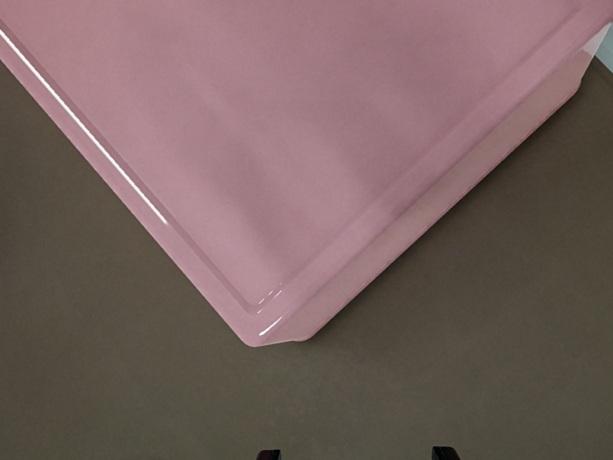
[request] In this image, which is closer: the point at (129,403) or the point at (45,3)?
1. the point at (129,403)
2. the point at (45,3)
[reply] 2
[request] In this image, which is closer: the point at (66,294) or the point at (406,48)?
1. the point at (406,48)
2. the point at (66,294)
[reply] 1
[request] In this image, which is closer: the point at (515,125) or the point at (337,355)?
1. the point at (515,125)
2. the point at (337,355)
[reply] 1
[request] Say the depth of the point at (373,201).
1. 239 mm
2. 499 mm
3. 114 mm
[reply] 1
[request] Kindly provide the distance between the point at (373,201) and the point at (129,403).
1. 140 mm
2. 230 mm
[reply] 2
